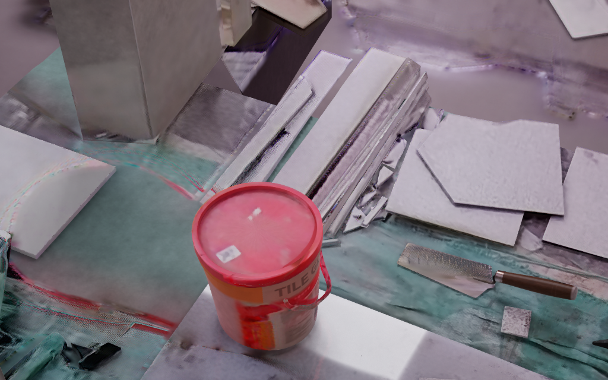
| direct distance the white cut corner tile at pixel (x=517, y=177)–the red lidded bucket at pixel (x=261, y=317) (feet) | 2 |
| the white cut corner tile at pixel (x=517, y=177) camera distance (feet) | 8 |
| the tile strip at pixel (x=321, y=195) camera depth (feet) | 8 |
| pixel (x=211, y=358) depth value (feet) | 7 |
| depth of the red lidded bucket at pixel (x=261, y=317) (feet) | 7 |
